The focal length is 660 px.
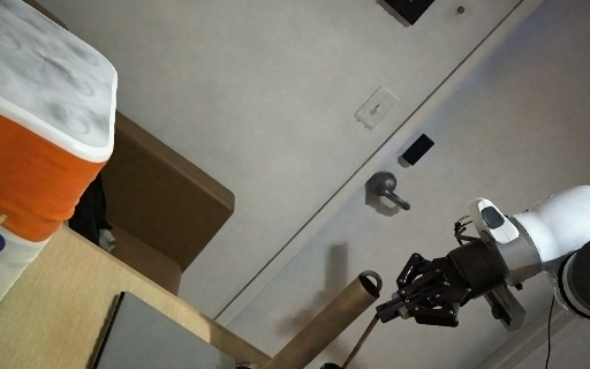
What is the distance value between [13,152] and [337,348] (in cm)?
177.7

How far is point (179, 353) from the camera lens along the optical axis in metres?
1.058

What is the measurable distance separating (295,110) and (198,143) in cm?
29.3

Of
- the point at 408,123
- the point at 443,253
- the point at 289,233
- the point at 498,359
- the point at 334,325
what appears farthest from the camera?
the point at 498,359

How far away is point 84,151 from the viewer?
0.766 metres

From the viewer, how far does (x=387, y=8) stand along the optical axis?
1745 millimetres

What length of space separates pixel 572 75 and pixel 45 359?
1655 millimetres

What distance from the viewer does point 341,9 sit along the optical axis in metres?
1.742

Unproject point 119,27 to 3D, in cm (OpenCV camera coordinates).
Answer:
(-46.2, -41.4, 173.9)

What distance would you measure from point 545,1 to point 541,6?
1.7 centimetres

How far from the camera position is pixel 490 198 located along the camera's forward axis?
2.109 metres

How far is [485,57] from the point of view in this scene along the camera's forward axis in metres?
1.795

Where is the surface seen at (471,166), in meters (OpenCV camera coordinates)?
(0.550, -0.056, 2.058)

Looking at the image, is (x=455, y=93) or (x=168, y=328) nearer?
(x=168, y=328)

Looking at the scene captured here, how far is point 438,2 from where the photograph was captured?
5.720 feet

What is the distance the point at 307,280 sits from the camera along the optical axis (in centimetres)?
221.6

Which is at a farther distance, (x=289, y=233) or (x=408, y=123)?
(x=289, y=233)
